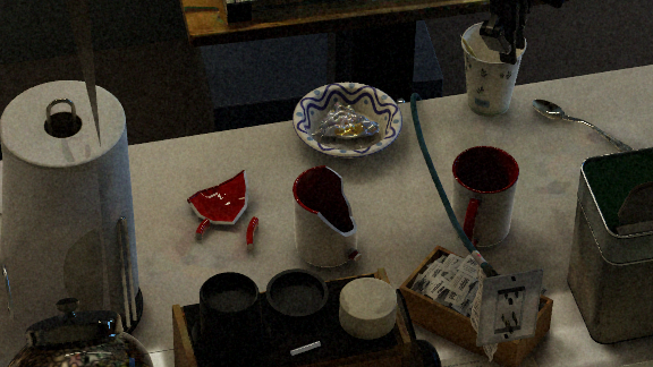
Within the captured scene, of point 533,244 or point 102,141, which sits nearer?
point 102,141

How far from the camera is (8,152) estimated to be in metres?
2.521

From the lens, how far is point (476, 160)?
2.855m

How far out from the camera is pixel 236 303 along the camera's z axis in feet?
8.017

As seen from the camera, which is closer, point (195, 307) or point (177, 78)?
point (195, 307)

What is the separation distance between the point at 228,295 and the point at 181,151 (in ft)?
1.864

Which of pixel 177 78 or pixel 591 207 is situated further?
pixel 177 78

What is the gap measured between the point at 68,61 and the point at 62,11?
0.521ft

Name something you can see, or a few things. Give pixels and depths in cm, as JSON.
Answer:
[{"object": "broken white mug", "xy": [329, 246], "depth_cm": 280.1}, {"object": "metal spoon", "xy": [551, 112], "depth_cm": 304.8}, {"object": "wall outlet", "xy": [493, 299], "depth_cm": 243.7}, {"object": "small round container", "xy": [357, 313], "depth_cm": 247.1}]

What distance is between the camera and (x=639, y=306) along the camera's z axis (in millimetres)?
2706

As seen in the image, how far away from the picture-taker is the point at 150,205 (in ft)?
9.553

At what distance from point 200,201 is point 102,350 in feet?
1.421

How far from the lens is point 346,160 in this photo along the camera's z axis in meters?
2.978

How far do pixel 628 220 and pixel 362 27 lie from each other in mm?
902

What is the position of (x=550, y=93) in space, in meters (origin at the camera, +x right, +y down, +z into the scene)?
(0.317, -0.128, 3.080)

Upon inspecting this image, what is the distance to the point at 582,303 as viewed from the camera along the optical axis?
276.9 centimetres

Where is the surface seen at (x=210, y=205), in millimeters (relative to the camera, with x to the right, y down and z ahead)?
(-155, 30, 2905)

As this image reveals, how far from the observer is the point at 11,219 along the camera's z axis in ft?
8.350
